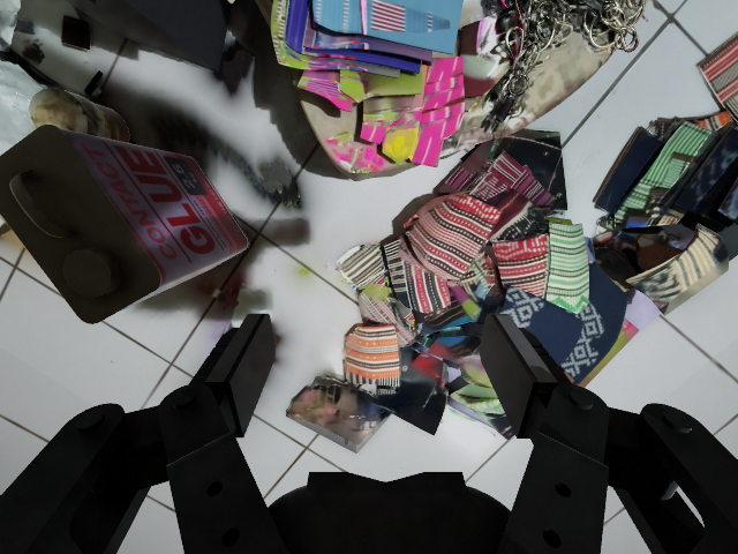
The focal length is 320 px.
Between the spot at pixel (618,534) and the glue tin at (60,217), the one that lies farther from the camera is the spot at pixel (618,534).
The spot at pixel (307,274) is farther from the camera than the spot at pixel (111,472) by 48 cm.
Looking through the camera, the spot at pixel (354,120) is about 30 cm away.
